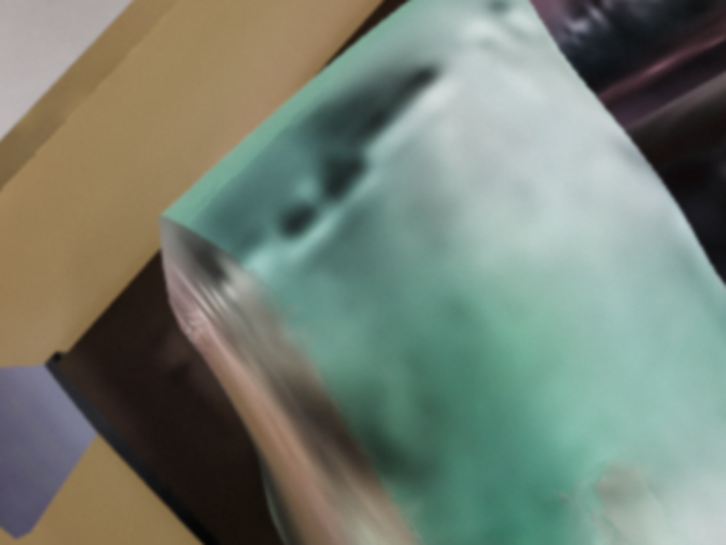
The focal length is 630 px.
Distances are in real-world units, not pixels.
A straight line from the point at 389,457 to the point at 126,291 would be 18.7cm long.
Relative to the camera, the point at 412,173 sits at a depth of 8.3cm.
Seen from the camera, the point at 85,391 lies at a depth of 22.2cm.
The camera is separated from the point at 696,535 by 8.5cm.
The segment joining the point at 138,87 and the point at 85,391 has a length of 16.8cm.
In this photo, of the point at 126,291 and the point at 73,89, the one closer to the camera is the point at 73,89.
From the lens, the point at 389,457 is about 7.4cm away.
